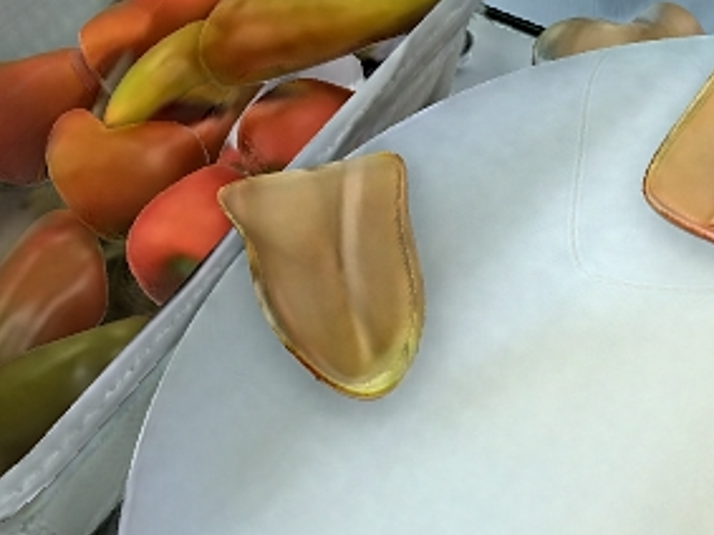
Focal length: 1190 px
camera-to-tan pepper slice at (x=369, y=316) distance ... 37.8 centimetres
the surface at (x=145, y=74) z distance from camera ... 55.2 centimetres
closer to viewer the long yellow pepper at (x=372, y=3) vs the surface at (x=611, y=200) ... the surface at (x=611, y=200)
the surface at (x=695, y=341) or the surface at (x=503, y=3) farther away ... the surface at (x=503, y=3)
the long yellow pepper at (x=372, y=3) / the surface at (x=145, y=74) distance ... 11.6 centimetres
